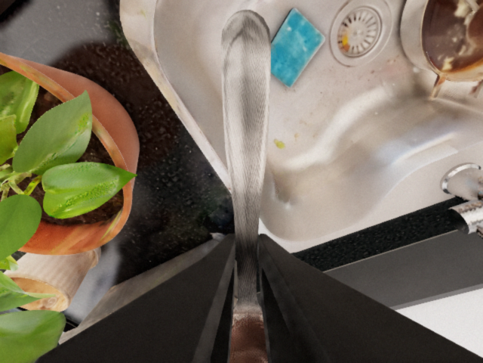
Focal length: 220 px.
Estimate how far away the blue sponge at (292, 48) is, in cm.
41.0
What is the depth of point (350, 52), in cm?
44.8
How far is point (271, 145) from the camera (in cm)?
53.8
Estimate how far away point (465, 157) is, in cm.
31.7
